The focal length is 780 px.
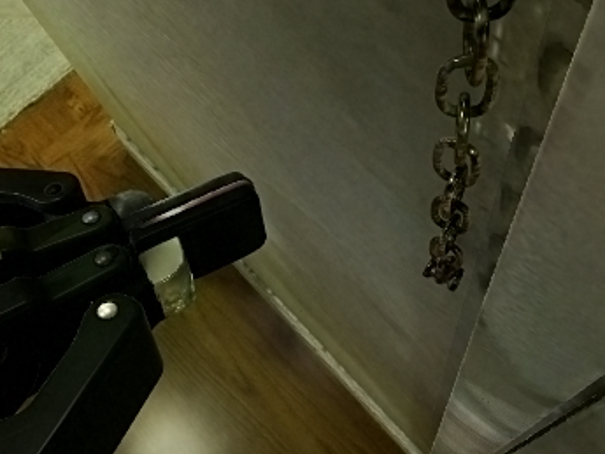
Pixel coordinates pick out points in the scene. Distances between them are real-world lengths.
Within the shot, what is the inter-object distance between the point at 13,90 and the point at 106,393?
1716 mm

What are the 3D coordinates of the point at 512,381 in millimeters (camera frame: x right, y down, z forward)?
(87, 64, 322)

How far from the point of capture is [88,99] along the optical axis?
1.73m

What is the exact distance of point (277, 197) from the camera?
56.2 cm

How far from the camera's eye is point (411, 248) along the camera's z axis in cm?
36.2

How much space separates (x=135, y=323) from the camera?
190mm

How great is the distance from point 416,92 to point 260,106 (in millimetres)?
182

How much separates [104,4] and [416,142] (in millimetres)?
373

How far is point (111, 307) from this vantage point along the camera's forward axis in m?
0.19

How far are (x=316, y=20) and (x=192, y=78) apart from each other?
256mm

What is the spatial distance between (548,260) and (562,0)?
7.1cm

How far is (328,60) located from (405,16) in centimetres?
7.3

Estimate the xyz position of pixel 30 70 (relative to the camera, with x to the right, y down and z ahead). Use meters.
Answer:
(-0.617, -0.355, 1.763)

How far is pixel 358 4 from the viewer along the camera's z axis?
21.6 centimetres

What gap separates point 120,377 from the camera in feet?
0.62

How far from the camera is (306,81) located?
307mm

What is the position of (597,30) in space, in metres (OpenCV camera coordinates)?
(0.043, -0.029, 0.113)

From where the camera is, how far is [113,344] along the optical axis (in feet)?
0.61
